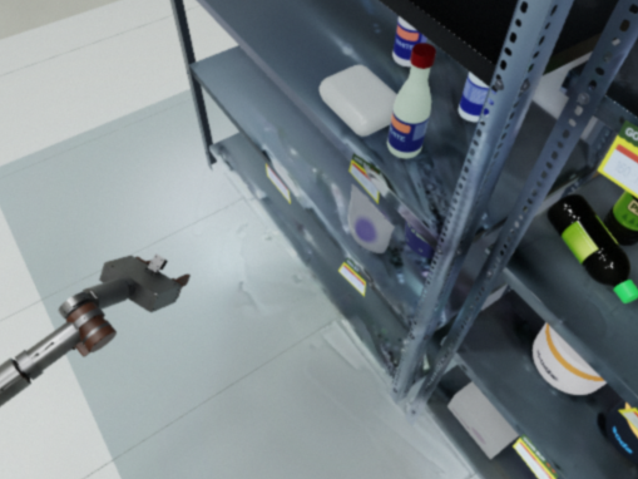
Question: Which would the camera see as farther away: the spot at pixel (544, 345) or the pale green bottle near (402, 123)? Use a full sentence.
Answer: Of the spot at pixel (544, 345) and the pale green bottle near (402, 123), the camera is farther from the spot at pixel (544, 345).

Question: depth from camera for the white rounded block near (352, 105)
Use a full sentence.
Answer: Looking through the camera, the white rounded block near (352, 105) is about 107.9 centimetres away.

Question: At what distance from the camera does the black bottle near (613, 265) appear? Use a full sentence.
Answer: From the lens, the black bottle near (613, 265) is about 87.4 centimetres away.

